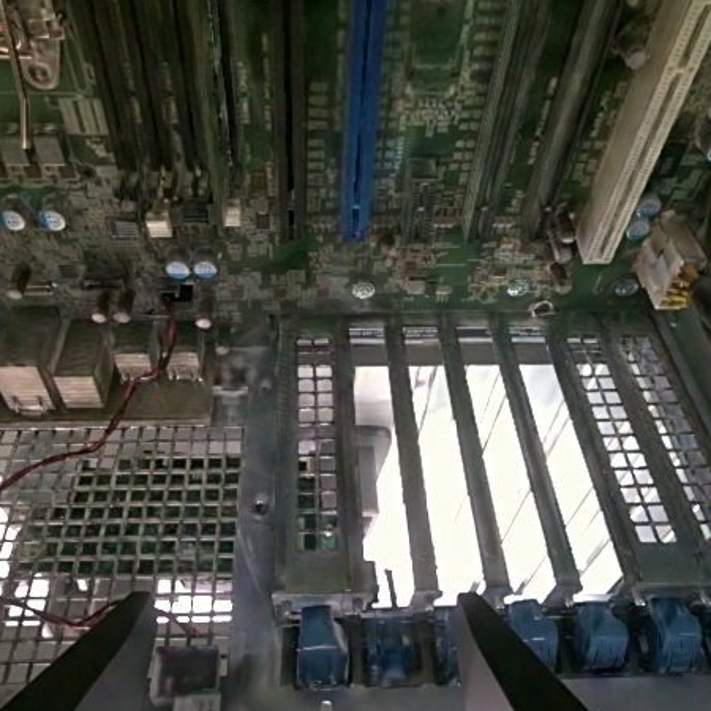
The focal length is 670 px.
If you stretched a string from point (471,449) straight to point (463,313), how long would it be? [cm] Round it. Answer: About 6 cm
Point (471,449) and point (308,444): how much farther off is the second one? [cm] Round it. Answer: About 13 cm
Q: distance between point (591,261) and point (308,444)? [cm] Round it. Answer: About 18 cm
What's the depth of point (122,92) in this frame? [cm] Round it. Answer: About 18 cm
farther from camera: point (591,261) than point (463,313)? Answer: Nope
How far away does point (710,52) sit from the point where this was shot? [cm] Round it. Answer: About 19 cm
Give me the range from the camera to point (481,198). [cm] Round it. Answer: About 21 cm
